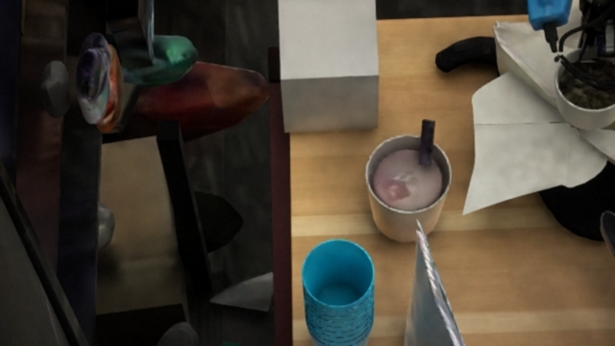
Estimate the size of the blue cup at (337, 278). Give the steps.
True size ~ 8.0 cm
Edges: (337, 239), (337, 311)
Size in the image = 311 - 239 = 72 px
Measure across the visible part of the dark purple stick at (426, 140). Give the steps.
True size ~ 5.4 cm
Edges: (425, 165), (428, 120)
Size in the image = sqrt((428 - 425)**2 + (165 - 120)**2) = 45 px
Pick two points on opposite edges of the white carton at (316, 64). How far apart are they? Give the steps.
True size ~ 11.6 cm
Edges: (279, 66), (378, 62)
Size in the image = sqrt((378 - 279)**2 + (66 - 62)**2) = 99 px
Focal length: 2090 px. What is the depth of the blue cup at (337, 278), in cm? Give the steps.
Distance from the camera = focal length * true size / size in the image = 2090 * 8.0 / 72 = 232.2 cm
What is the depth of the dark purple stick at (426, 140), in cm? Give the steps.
Distance from the camera = focal length * true size / size in the image = 2090 * 5.4 / 45 = 250.8 cm
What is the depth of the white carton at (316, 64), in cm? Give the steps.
Distance from the camera = focal length * true size / size in the image = 2090 * 11.6 / 99 = 244.9 cm
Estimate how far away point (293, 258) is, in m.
2.513
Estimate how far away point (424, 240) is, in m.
2.243
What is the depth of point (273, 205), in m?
2.585
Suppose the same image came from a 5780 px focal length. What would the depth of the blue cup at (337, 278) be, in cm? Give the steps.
Distance from the camera = focal length * true size / size in the image = 5780 * 8.0 / 72 = 642.2 cm
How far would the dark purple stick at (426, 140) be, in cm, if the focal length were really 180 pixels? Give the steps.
Distance from the camera = focal length * true size / size in the image = 180 * 5.4 / 45 = 21.6 cm
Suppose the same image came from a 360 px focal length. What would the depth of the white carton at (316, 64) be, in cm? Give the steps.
Distance from the camera = focal length * true size / size in the image = 360 * 11.6 / 99 = 42.2 cm
